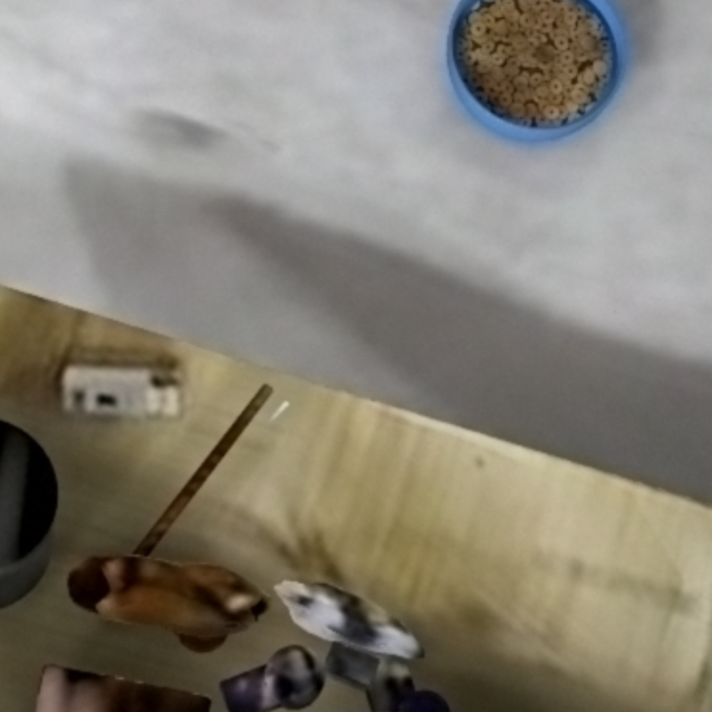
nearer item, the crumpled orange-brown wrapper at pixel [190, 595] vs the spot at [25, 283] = crumpled orange-brown wrapper at pixel [190, 595]
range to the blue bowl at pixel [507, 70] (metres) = 1.73
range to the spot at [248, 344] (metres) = 1.90
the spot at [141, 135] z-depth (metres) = 1.74
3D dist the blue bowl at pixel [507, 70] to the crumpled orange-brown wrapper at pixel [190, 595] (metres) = 0.36
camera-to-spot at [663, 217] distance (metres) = 1.74
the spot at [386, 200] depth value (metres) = 1.73
